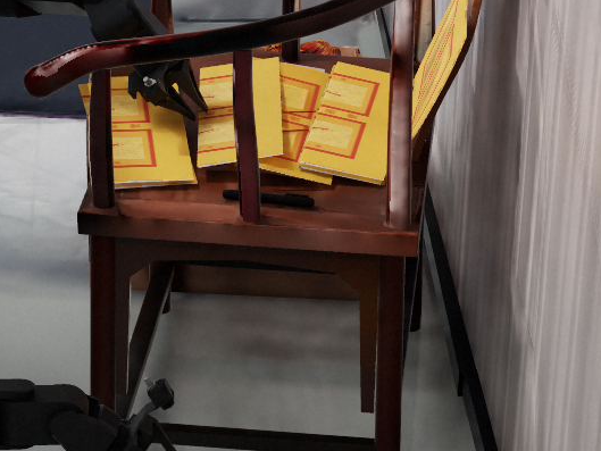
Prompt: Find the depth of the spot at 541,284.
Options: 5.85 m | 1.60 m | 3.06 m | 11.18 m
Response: 3.06 m

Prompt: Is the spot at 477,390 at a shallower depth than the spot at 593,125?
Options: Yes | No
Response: No

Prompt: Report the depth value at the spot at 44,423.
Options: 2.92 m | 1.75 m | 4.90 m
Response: 2.92 m

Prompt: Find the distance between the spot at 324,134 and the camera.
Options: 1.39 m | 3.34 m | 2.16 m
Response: 3.34 m

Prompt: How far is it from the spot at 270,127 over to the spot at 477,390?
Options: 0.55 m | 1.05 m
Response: 0.55 m

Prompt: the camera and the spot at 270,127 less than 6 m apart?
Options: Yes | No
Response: Yes

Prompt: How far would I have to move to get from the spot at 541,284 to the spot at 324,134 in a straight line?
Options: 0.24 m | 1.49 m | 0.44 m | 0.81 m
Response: 0.44 m

